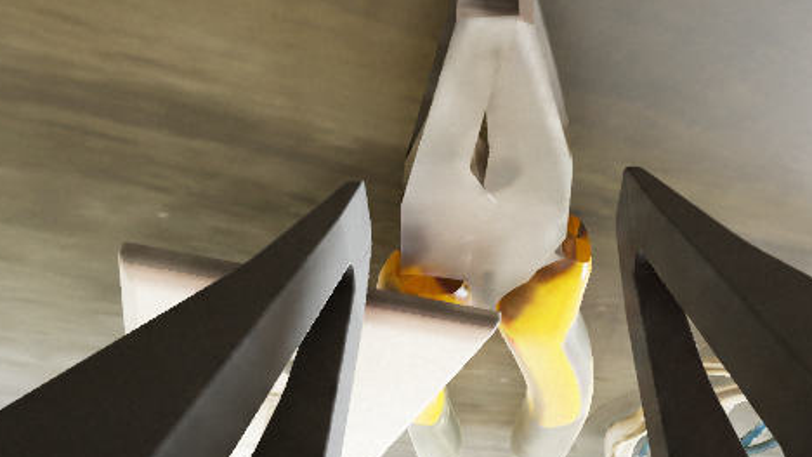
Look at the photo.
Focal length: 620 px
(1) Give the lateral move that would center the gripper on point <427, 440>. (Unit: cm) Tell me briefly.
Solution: The lateral shift required before the jaws line up with point <427, 440> is 2.0 centimeters left.
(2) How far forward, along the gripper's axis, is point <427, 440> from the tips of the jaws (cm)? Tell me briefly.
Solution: Along the tool axis, point <427, 440> sits beyond the tool tip by 1.9 centimeters.
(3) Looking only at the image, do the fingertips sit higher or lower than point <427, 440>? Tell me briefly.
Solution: The fingertips are higher in the image.
